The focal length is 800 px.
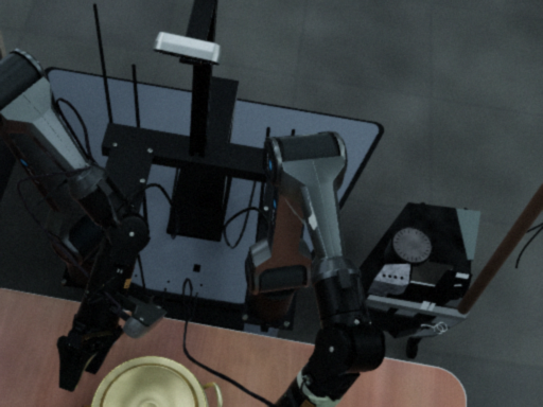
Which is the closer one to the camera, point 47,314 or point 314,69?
point 47,314

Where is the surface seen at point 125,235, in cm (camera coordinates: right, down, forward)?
(-20.2, 4.5, 110.8)

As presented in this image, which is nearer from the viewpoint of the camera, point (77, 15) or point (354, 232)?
point (354, 232)

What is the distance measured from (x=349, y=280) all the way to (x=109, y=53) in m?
1.87

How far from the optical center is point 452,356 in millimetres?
2165

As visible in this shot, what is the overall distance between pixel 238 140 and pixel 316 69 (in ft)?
2.20

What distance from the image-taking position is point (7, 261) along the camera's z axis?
216.3 centimetres

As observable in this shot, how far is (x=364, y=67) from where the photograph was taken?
268.7cm

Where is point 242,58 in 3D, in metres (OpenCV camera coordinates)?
(-0.096, -0.478, 2.645)

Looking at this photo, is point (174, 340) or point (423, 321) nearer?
point (174, 340)

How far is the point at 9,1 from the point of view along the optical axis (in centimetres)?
266.0

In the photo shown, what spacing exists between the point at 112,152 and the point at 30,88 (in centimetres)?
47.3

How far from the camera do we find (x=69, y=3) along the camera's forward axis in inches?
105.75

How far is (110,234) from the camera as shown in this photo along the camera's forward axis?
1.10m

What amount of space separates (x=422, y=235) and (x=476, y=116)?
0.84 metres

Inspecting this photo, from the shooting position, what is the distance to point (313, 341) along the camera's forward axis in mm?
2141

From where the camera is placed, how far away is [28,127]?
41.08 inches
